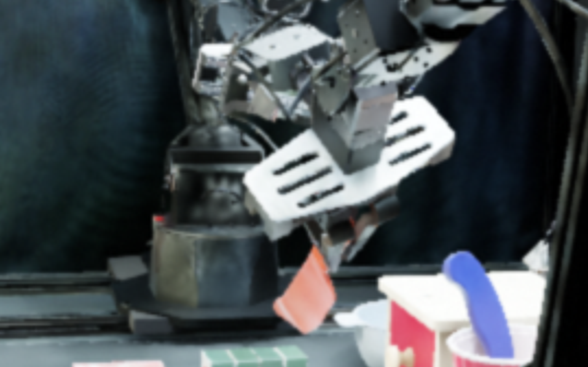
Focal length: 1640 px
I need the actual distance from the surface at (427,223) to the red knife near (307,304), not the on-screen one. (in m) Answer in a sentence.
distance from the surface at (427,223) to the red knife near (307,304) is roughly 0.65 metres
Is the red knife near (307,304) nearer to the camera than the surface at (567,208), or the other way round? Answer in a sentence.
Between the surface at (567,208) and the red knife near (307,304), the one closer to the camera is the surface at (567,208).
The surface at (477,239) — depth, in m? Answer in a sentence.
The surface at (477,239) is at a depth of 1.93 metres.
How far is the surface at (261,320) from where the picture was taken, in m? Answer in a sentence.
The image puts the surface at (261,320) at a depth of 1.63 metres.
please estimate depth for the surface at (425,138)
(in m) Answer in a sentence.
Measured from the camera, the surface at (425,138) is 1.13 metres away.
Range to the surface at (95,88), in m? Answer in a sentence.
Seen from the camera, the surface at (95,88) lies at a depth of 1.82 metres.
The surface at (92,25) is less than 0.9 metres from camera, true? (yes/no)
No
camera to the surface at (427,223) distance pls
(in m) Answer in a sentence.
The distance from the camera to the surface at (427,223) is 1.91 metres.
